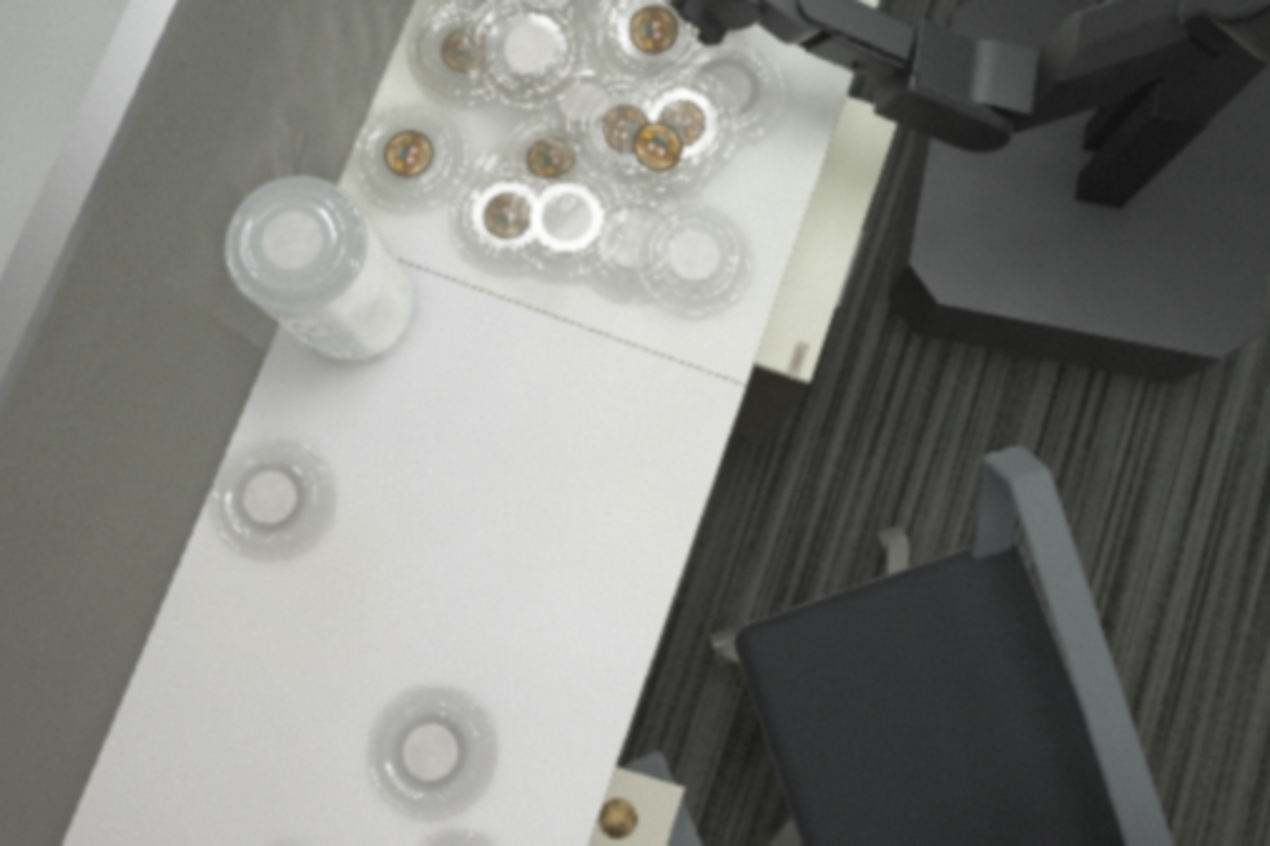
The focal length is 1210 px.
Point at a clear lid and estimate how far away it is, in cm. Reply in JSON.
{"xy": [530, 176], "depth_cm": 152.8}
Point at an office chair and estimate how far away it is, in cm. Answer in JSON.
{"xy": [847, 684], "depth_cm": 173.8}
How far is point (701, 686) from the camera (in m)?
2.17
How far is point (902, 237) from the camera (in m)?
2.22
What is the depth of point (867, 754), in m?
1.72
